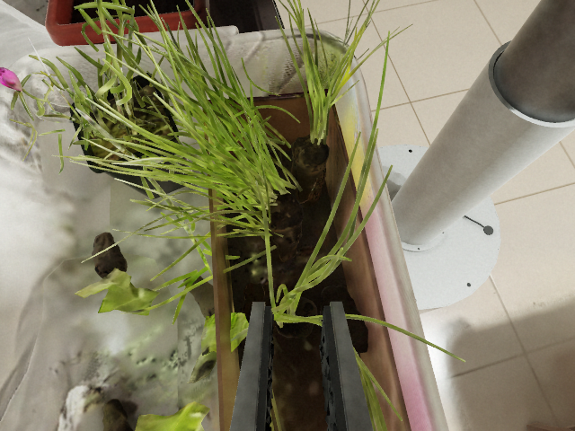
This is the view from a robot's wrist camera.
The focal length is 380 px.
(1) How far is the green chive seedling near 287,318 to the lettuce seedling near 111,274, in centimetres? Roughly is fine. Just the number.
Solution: 14
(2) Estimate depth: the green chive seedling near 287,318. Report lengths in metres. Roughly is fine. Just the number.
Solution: 0.22
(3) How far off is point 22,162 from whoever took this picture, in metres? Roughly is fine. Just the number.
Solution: 0.28
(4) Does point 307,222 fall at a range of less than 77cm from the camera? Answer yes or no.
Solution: Yes
